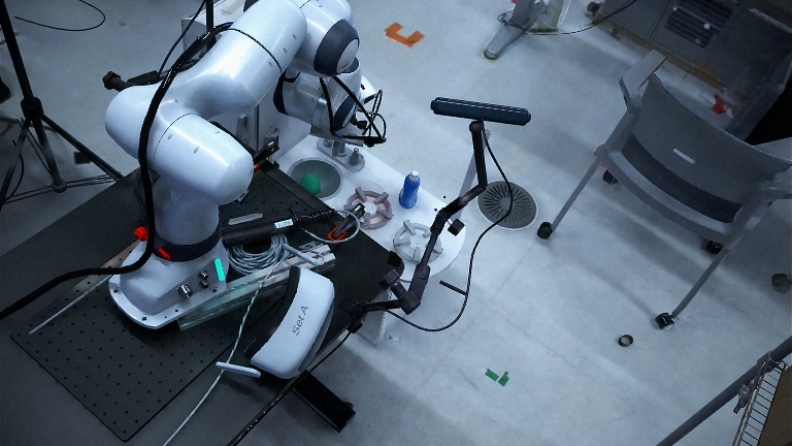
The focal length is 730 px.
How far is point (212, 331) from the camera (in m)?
1.378
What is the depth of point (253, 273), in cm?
142.6
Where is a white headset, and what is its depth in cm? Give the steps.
Location: (303, 298)
Endpoints: (269, 372), (322, 275)
Size in the image = sqrt((322 - 269)**2 + (372 - 275)**2) = 111 px
True size ~ 19.6 cm
Distance = focal length * true size / size in the image = 730 * 19.6 / 111 = 128.9 cm
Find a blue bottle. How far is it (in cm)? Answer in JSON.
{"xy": [413, 188], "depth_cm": 198.4}
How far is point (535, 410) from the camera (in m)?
2.223
